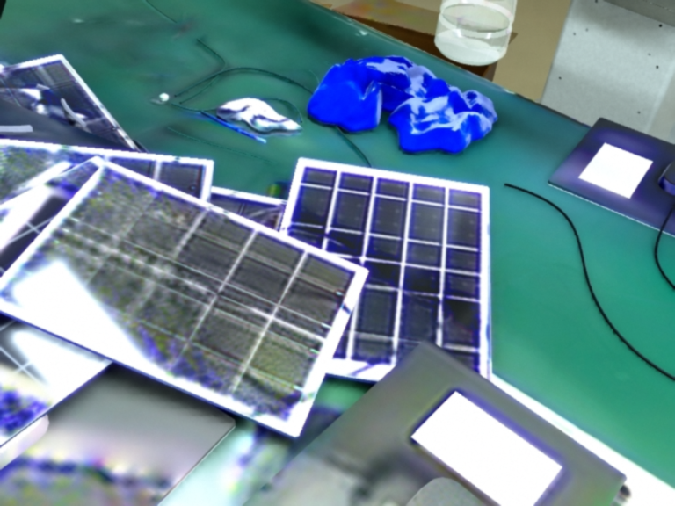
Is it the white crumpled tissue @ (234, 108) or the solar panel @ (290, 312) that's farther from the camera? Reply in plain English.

Given the white crumpled tissue @ (234, 108) and the solar panel @ (290, 312), the farther one from the lens is the white crumpled tissue.

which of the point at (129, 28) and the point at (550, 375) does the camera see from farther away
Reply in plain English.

As for the point at (129, 28) and the point at (550, 375), the farther away is the point at (129, 28).

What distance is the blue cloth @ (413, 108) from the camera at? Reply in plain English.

Seen from the camera, the blue cloth @ (413, 108) lies at a depth of 83.6 centimeters.

